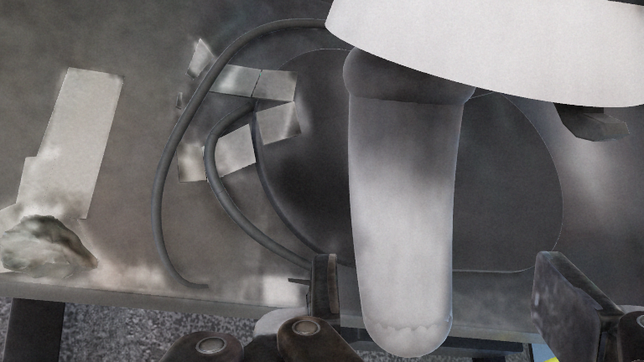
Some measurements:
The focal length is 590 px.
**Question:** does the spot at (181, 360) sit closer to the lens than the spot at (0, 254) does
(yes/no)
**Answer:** yes

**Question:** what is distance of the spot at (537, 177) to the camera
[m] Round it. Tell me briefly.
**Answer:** 0.32 metres from the camera.

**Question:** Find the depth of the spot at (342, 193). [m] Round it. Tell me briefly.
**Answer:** Depth: 0.26 metres.

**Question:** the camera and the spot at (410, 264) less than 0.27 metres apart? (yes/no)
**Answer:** yes

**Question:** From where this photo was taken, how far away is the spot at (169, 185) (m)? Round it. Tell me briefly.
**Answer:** Maybe 0.22 metres.

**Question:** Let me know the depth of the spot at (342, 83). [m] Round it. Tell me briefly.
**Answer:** I'd say 0.28 metres.

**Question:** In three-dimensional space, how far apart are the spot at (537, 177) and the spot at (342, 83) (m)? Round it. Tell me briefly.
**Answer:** Somewhere around 0.13 metres.

